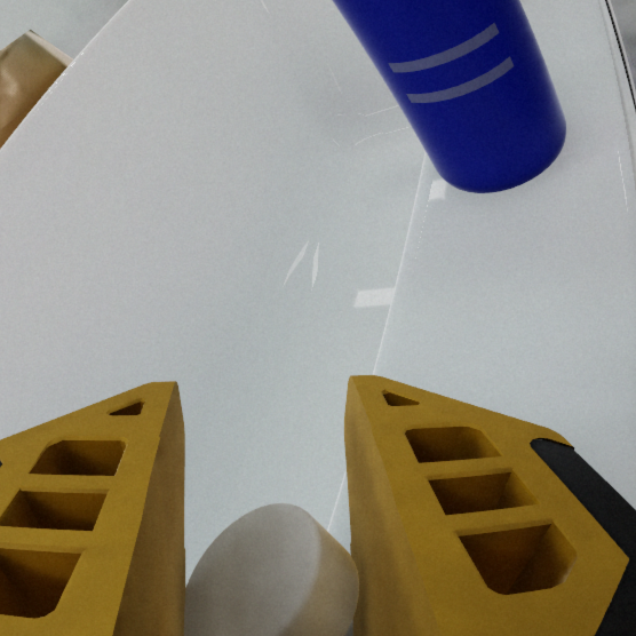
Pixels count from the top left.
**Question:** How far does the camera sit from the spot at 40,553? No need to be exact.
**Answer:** about 5 centimeters

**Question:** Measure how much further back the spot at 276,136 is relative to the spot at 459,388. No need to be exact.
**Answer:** about 91 centimeters

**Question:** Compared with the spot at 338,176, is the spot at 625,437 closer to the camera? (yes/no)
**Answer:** yes

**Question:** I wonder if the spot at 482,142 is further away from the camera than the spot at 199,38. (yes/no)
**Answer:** no

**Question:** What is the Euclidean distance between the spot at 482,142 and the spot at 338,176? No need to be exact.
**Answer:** about 96 centimeters

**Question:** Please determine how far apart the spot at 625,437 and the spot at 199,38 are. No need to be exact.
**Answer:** about 106 centimeters

